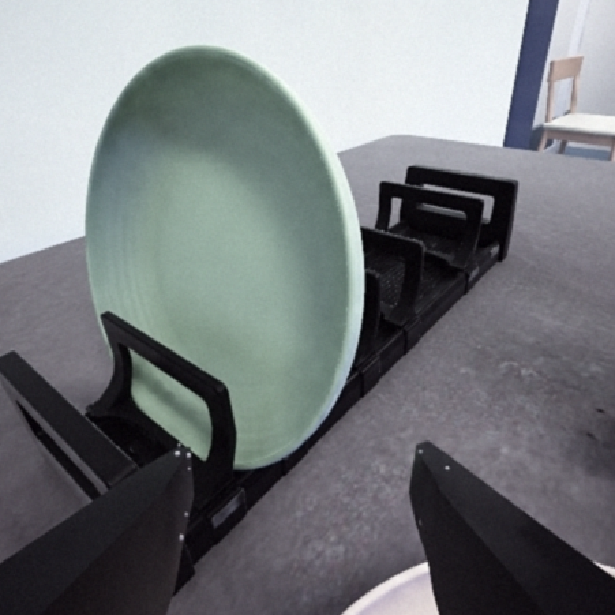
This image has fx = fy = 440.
Is it the point at x=119, y=71 or the point at x=430, y=101 that's farther from the camera?
the point at x=430, y=101
the depth at the point at x=557, y=272?
roughly 41.4 cm
Looking at this photo, is the point at x=387, y=367 or the point at x=296, y=452 farther from where the picture was taken?
the point at x=387, y=367
Please report the distance between the lens and the point at x=147, y=483.
roughly 6.4 cm
What is the distance between the camera and the point at x=349, y=525?
roughly 21.5 cm
Please determine how far apart the point at x=430, y=101 and the point at x=119, y=71 are.
roughly 76.1 cm
What's the spatial distance between the point at x=387, y=367 and the point at x=349, y=525?
roughly 11.6 cm
